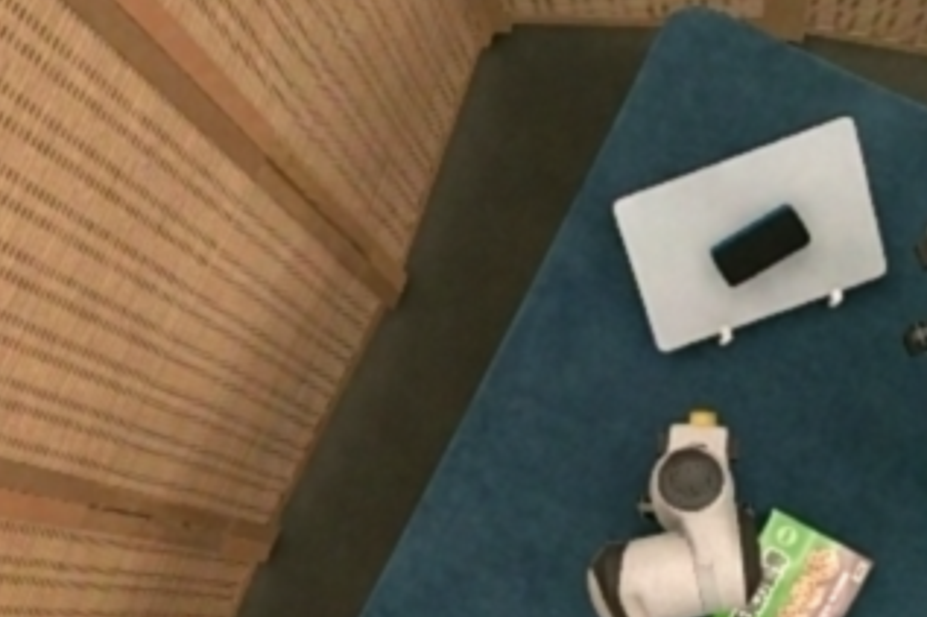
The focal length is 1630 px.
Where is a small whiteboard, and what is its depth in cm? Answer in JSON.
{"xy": [840, 235], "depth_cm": 196.8}
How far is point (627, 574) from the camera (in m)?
1.712
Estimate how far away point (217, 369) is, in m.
2.277
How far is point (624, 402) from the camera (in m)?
2.093
